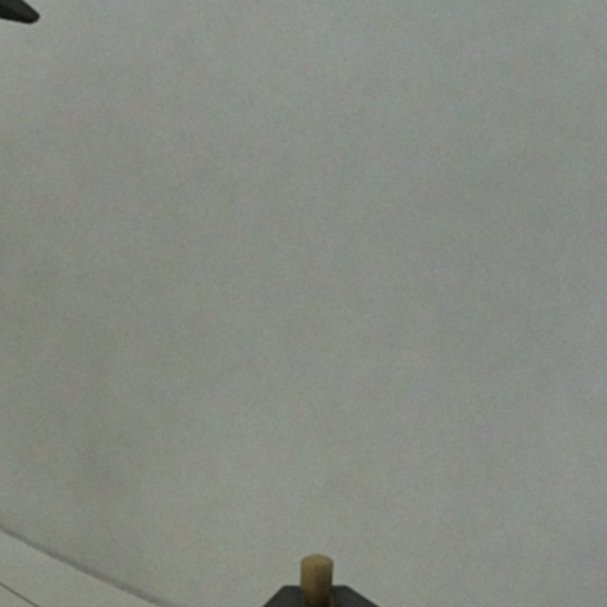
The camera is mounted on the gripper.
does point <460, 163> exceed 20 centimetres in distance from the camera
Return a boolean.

True

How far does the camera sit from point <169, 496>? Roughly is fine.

44 centimetres

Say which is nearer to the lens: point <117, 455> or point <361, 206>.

Point <361, 206>

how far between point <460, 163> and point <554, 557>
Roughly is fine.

31 centimetres

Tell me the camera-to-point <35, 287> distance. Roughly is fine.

53 centimetres

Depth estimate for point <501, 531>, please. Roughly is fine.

33 centimetres

